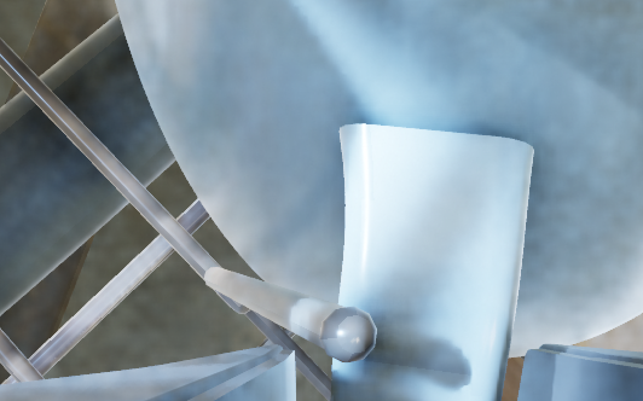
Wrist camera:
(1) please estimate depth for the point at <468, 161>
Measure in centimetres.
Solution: 7 cm
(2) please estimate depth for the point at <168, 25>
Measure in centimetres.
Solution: 8 cm
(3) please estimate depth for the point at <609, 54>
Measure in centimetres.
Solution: 6 cm
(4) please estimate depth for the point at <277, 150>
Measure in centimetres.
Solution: 8 cm
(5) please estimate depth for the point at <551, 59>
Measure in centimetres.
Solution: 6 cm
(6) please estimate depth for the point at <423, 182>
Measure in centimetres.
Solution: 7 cm
